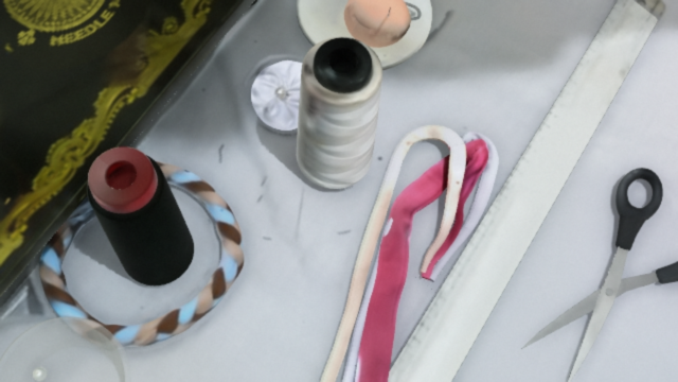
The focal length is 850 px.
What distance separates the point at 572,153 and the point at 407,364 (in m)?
0.178

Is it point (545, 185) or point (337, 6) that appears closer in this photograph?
point (545, 185)

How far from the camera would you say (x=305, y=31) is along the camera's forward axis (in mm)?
582

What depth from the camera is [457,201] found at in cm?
52.4

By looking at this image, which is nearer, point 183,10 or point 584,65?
point 183,10

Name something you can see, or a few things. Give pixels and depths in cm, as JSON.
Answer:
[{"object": "white thread spool", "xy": [341, 66], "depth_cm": 45.9}, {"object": "black thread spool", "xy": [143, 204], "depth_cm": 41.1}, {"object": "black handled scissors", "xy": [628, 228], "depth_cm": 52.5}]

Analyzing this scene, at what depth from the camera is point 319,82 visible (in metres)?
0.441

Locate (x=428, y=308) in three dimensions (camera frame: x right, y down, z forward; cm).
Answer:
(5.3, 7.0, 50.6)

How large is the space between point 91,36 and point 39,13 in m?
0.036

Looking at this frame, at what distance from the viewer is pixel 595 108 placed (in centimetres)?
56.5

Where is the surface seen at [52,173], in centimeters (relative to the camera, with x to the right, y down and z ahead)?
(-15.5, -0.9, 46.0)

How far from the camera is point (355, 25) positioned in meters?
0.564

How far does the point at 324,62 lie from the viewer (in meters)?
0.439

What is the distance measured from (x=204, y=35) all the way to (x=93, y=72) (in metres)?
0.067

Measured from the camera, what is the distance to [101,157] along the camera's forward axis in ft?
1.349

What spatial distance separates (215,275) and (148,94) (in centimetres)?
11.2

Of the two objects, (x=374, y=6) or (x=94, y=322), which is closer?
(x=94, y=322)

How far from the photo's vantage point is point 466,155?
0.545 meters
